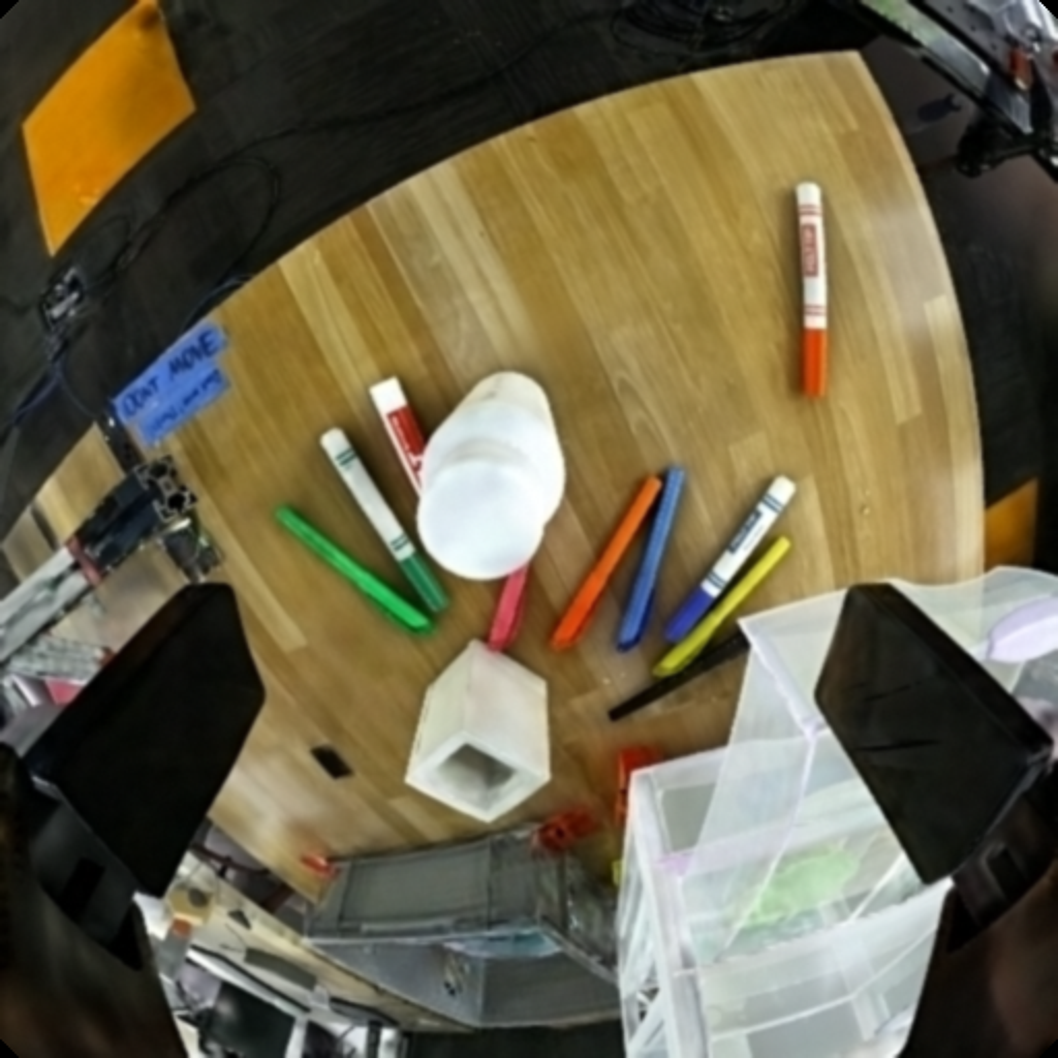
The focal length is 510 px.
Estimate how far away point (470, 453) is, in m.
0.13
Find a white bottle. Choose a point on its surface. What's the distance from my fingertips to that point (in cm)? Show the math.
Where the fingertips would meet: pixel (535, 604), depth ≈ 7.6 cm
White bottle: pixel (501, 416), depth ≈ 15.6 cm
Forward = object depth - fingertip depth = 15.6 - 7.6 = 8.0 cm
Right of the fingertips ≈ -1.0 cm
Down from the fingertips ≈ -4.7 cm
Total distance = √(forward² + right² + down²) = √(8.0² + (-1.0)² + (-4.7)²) = 9.3 cm
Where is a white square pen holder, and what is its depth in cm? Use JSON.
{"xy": [457, 742], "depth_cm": 27.4}
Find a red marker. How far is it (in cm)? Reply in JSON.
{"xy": [401, 437], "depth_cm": 28.4}
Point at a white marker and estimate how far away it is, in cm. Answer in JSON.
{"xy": [387, 532], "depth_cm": 31.0}
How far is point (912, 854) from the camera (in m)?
0.04
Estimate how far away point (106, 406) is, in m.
0.29
